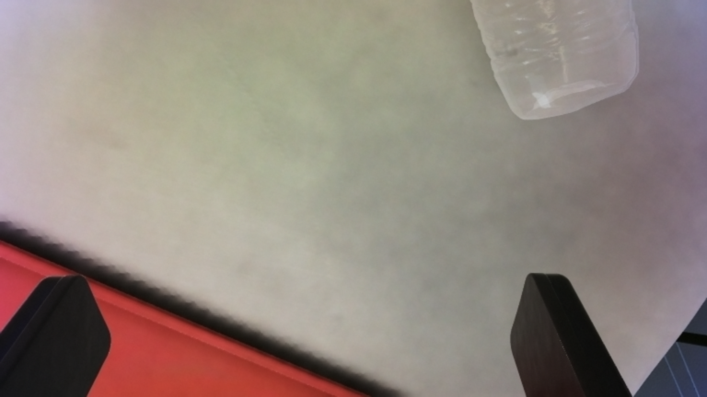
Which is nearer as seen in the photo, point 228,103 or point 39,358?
point 39,358

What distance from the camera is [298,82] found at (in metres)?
0.254

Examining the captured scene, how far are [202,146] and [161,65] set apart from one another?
4.6cm

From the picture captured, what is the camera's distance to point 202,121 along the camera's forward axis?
25.1 centimetres

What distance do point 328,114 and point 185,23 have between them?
0.288ft

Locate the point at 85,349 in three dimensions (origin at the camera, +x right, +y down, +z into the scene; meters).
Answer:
(-0.052, 0.029, 0.089)

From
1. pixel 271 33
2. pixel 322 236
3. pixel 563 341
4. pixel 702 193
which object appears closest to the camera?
pixel 563 341

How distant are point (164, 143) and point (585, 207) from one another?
0.258 metres

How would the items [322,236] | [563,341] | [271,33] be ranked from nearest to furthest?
[563,341] → [271,33] → [322,236]

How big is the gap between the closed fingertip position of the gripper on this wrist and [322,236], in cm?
16.9

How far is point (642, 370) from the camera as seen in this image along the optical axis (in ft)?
1.076

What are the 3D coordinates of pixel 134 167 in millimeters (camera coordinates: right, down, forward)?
(-120, -17, 252)

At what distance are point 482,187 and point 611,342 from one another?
0.151 metres

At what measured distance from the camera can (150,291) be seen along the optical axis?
0.267 meters

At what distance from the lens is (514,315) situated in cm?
30.4

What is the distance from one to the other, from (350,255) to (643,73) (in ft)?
0.691

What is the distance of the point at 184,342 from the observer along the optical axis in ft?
0.895

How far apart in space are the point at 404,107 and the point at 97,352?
0.207m

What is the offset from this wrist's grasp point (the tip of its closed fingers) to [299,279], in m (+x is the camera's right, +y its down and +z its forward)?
(-0.023, 0.035, 0.173)

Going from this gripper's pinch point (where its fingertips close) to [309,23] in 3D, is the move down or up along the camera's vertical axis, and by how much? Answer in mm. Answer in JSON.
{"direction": "up", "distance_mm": 109}

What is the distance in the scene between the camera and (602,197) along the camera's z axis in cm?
29.5

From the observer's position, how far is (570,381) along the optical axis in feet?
0.232

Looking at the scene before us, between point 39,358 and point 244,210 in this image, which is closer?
point 39,358

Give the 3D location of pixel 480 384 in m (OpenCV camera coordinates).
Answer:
(0.086, 0.126, 0.312)

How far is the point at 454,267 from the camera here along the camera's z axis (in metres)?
0.291

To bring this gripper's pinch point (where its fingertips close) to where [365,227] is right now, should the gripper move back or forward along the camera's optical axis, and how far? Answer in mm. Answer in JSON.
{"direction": "forward", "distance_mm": 171}

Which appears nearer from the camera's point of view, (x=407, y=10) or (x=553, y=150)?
(x=407, y=10)
